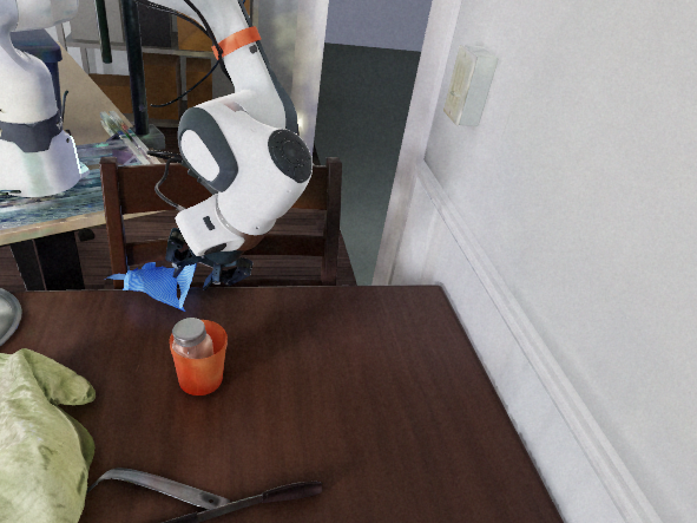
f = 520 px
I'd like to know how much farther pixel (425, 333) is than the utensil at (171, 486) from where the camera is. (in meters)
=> roughly 0.290 m
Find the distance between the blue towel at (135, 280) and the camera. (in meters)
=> roughly 0.855 m
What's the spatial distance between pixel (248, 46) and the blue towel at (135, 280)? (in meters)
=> roughly 0.421 m
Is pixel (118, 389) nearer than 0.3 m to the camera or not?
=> no
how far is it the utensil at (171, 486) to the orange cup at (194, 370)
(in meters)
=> roughly 0.146 m
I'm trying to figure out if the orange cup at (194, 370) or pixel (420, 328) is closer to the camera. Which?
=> the orange cup at (194, 370)
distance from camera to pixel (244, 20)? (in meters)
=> roughly 0.686 m
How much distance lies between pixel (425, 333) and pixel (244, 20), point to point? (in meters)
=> roughly 0.563 m
